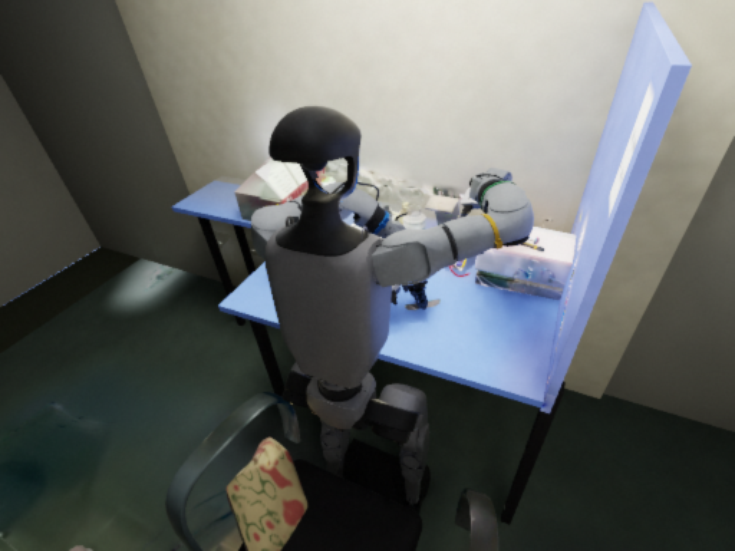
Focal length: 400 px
the point at (643, 350) depth = 142.1 cm
direct distance the point at (652, 303)–the point at (362, 365) = 112.6 cm
distance the point at (315, 392) to the point at (418, 276) = 37.9 cm
